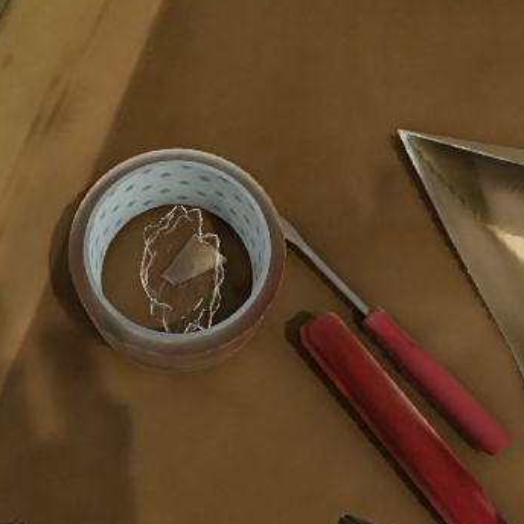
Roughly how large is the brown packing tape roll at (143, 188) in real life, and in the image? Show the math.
True span: about 10.2 cm
Edge pixels: (100, 333), (254, 179)
Span in pixels = sqrt((254 - 100)^2 + (333 - 179)^2) = 218 px
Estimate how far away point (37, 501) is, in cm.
29.0
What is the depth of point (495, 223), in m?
0.342
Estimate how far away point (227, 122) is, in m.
0.375
